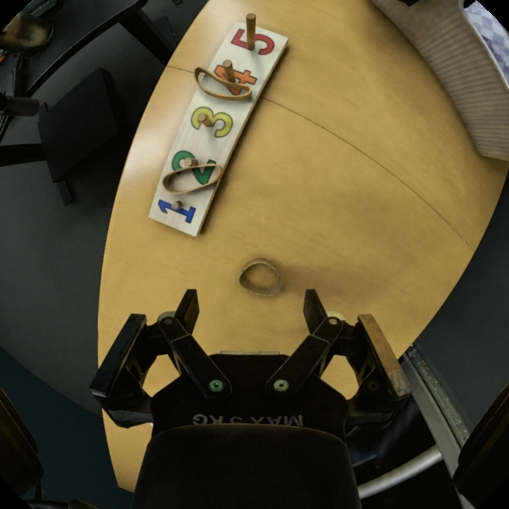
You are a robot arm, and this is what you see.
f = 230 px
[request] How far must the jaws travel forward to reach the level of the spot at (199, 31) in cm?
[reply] around 6.5 cm
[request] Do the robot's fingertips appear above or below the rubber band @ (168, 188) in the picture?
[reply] below
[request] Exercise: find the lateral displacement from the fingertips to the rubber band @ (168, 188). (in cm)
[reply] 7.5 cm to the left
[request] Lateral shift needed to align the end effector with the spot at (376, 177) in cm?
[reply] 12.7 cm to the right
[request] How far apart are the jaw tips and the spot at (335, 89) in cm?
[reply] around 20.6 cm
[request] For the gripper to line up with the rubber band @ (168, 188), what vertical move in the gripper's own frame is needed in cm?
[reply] 7.9 cm up
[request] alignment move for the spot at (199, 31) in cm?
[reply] 5.3 cm to the left / 24.5 cm up
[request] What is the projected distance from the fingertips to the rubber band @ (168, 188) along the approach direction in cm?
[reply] around 4.4 cm
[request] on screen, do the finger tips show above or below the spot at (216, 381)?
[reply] above
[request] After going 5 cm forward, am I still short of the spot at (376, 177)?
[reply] yep
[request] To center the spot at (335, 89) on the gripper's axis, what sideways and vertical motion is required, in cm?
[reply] 8.0 cm to the right / 17.8 cm up
